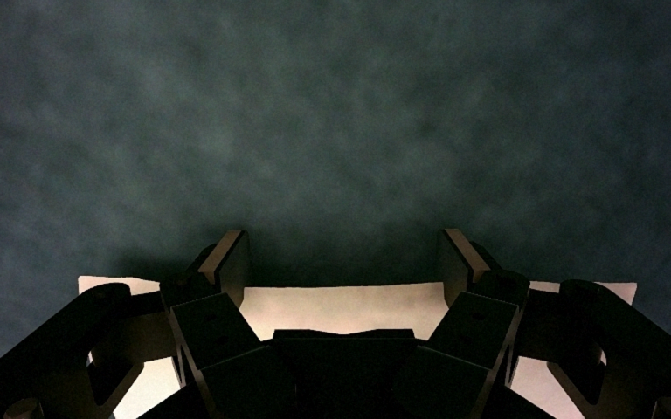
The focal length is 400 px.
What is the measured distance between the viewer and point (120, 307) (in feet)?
0.329

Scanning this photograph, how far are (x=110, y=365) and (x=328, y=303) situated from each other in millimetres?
69

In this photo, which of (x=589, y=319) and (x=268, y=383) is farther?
(x=589, y=319)

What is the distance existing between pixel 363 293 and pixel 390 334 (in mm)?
56

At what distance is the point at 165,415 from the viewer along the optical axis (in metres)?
0.067

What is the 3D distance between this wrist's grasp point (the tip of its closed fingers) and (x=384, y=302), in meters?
0.025

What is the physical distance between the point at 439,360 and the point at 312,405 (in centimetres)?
2.3

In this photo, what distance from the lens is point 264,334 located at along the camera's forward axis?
14.4 cm

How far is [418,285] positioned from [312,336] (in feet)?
0.215

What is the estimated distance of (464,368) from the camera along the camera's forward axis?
0.064m

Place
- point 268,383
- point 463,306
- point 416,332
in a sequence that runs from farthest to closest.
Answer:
point 416,332
point 463,306
point 268,383

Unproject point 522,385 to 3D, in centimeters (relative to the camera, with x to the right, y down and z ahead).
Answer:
(6.7, 6.3, 14.4)

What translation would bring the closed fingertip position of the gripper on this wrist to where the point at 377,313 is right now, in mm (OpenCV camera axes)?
(12, 21, -12)

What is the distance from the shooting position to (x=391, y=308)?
0.470 feet

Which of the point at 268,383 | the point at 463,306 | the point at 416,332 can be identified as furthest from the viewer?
the point at 416,332

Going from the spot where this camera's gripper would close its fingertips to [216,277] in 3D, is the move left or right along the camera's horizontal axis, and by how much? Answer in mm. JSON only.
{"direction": "left", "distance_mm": 37}

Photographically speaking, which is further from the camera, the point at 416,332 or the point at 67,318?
the point at 416,332

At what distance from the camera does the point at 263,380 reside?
6.2 cm

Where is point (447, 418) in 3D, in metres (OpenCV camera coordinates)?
(0.015, 0.028, 0.055)

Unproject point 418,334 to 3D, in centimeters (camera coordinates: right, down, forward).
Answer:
(2.9, 4.4, 14.2)

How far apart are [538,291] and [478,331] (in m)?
0.044

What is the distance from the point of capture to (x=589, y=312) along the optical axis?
0.092 meters

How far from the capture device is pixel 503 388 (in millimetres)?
72

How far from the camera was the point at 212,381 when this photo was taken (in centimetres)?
6.2

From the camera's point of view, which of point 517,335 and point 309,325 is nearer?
point 517,335

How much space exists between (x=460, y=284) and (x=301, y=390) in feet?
0.223
